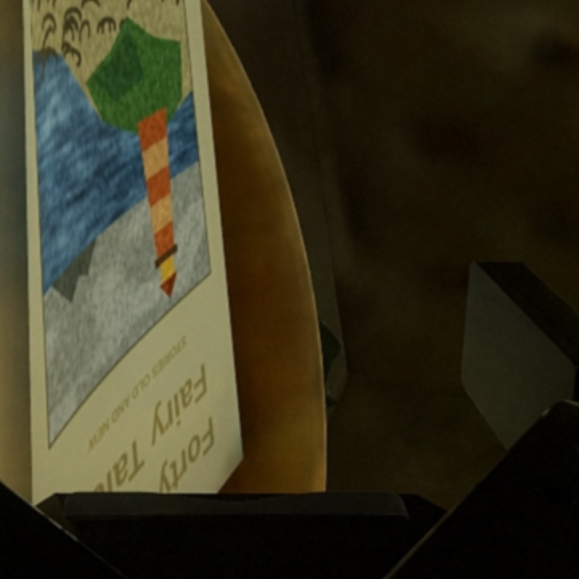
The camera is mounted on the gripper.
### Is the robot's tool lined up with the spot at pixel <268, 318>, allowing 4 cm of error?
No

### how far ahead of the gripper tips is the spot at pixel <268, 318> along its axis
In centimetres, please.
~16.6 cm

